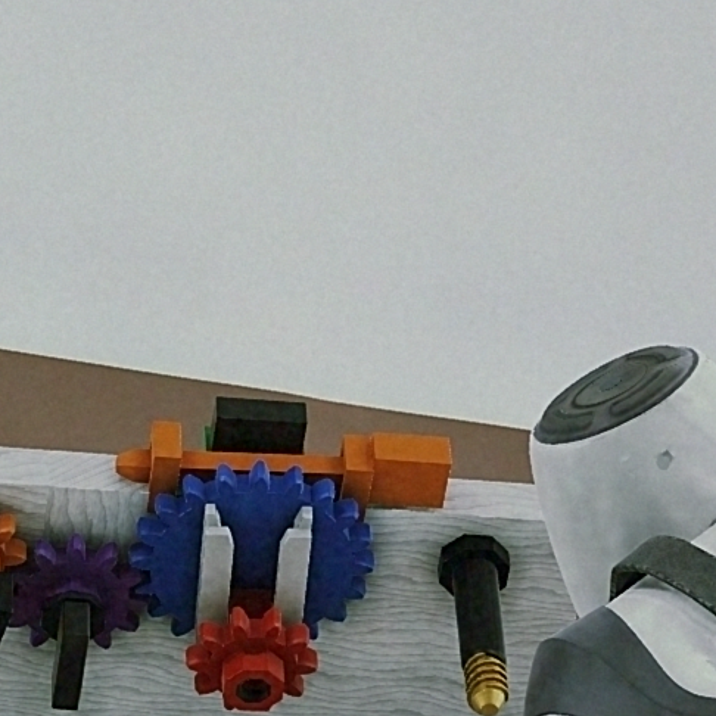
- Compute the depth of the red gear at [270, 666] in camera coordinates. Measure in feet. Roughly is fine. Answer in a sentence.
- Along the camera's viewing axis, the red gear at [270, 666] is 8 ft out.
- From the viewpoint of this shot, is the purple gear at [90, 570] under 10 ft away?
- Yes
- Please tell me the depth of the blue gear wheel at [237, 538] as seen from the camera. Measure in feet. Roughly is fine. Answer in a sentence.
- As far as I can tell, the blue gear wheel at [237, 538] is 8 ft from the camera.
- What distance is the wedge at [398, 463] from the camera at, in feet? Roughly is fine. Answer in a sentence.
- Relative to the camera, the wedge at [398, 463] sits at a depth of 8 ft.
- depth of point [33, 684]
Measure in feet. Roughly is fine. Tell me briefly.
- The camera's distance to point [33, 684] comes out to 8 ft.
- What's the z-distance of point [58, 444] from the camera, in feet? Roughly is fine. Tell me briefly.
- Point [58, 444] lies at roughly 9 ft from the camera.
